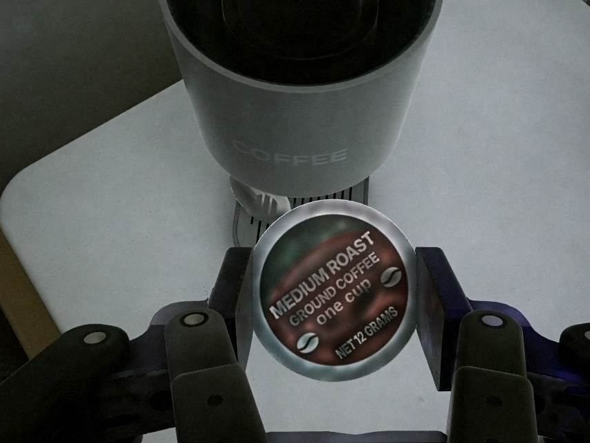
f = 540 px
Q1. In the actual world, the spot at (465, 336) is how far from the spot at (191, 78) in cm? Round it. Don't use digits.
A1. Fifteen centimetres

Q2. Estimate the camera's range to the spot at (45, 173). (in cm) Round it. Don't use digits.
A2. Forty-nine centimetres

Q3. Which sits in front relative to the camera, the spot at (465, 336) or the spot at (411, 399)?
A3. The spot at (465, 336)

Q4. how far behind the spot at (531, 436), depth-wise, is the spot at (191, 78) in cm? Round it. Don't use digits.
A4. Thirteen centimetres

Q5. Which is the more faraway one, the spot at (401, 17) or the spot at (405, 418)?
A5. The spot at (405, 418)

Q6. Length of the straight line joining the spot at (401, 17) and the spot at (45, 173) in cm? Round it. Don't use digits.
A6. Thirty-eight centimetres

